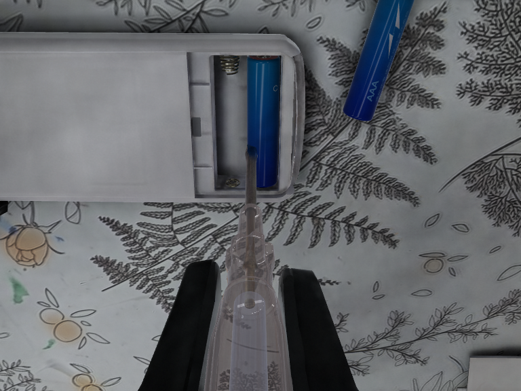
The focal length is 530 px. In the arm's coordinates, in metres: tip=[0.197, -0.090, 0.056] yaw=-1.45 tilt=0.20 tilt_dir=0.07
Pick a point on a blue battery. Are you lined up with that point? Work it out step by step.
Blue battery: at (381, 58)
Spot straight below the gripper: (252, 153)
Gap right in the image ≈ 0.040 m
Gap up in the image ≈ 0.029 m
Image right, in the arm's axes = (cos(yaw), sin(yaw)) = (cos(-1.45), sin(-1.45)) = (0.121, -0.993)
Image up, in the arm's axes = (-sin(yaw), cos(yaw)) = (0.993, 0.121)
Move = gap right × image right + gap up × image up = 0.040 × (0.121, -0.993) + 0.029 × (0.993, 0.121) = (0.034, -0.036) m
Target = tip + move = (0.197, -0.090) + (0.034, -0.036) = (0.231, -0.126) m
Length of the move = √(0.034² + (-0.036)²) = 0.050 m
Lined up (within 0.02 m)? 0.050 ≥ 0.02, so no
